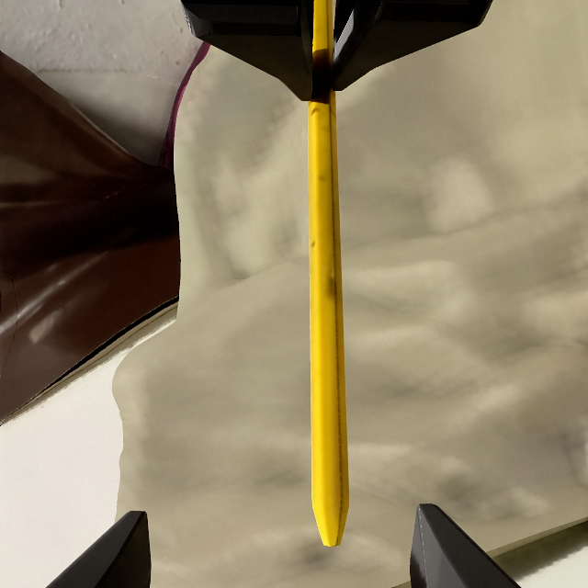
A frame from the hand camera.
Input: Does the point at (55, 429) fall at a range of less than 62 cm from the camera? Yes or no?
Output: yes
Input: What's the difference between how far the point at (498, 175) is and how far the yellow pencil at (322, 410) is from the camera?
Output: Approximately 17.5 cm.
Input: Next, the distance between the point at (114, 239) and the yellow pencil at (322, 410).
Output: Roughly 37.9 cm in a straight line.
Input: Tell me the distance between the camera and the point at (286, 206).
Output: Its depth is about 36.6 cm.
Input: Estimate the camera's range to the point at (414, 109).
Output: It's about 34.0 cm away.
